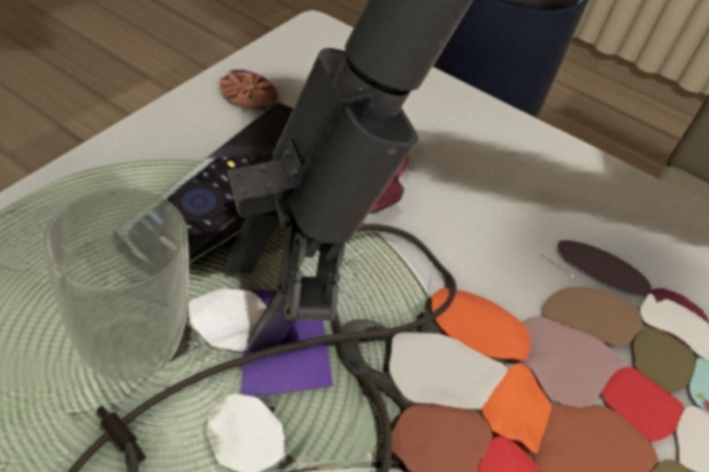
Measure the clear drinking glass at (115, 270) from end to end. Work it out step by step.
Actual span ≈ 12.6 cm
Endpoints: (115, 187), (115, 379)
Span in pixels = 379 − 187 = 192 px
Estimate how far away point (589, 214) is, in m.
0.64
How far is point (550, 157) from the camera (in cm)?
69.3
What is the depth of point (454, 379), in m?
0.48
